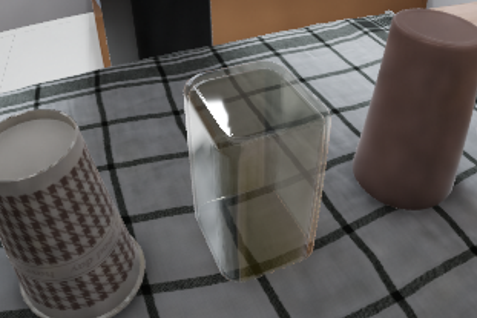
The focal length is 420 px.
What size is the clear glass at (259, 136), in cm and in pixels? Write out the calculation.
Physical size ≈ 11.0 cm
Edge pixels: (253, 61), (272, 271)
Apparent size = sqrt((272 - 253)^2 + (271 - 61)^2) = 211 px
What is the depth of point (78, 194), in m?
0.162
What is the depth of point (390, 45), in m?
0.220
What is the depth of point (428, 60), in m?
0.197
